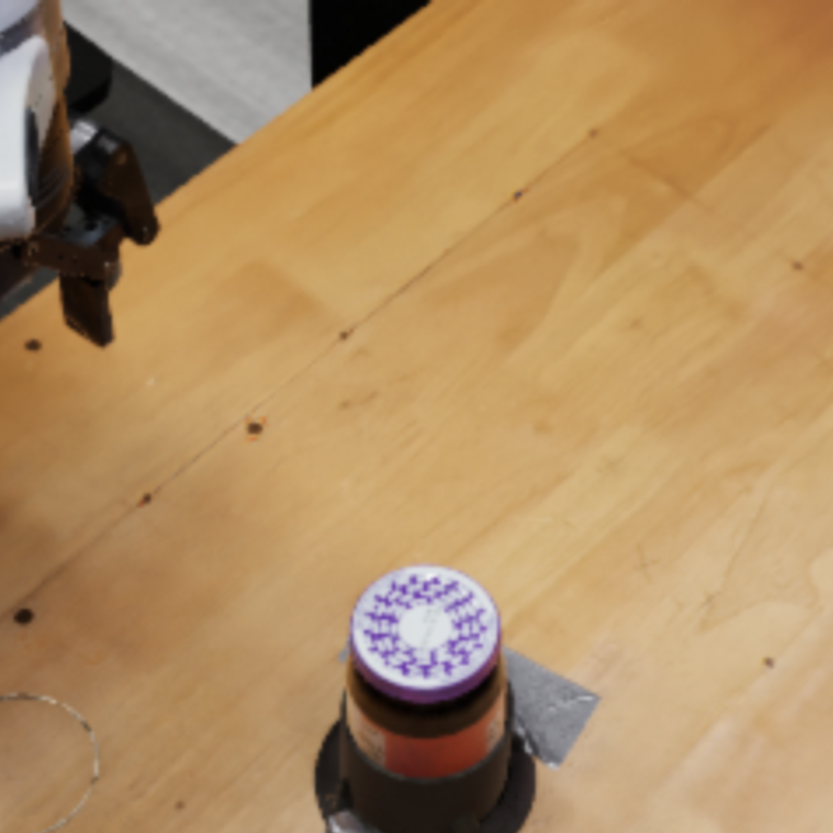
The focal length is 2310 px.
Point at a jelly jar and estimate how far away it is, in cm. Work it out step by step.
Position in the image: (421, 750)
Edges: (347, 716), (503, 713)
Size in the image = √((503 - 347)² + (716 - 713)²) = 156 px
Physical size ≈ 6.9 cm
Distance = focal length · physical size / size in the image = 2310 · 6.9 / 156 = 102.2 cm
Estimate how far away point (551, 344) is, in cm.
127.8
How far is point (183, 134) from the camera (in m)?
2.502
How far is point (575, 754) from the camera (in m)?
1.131
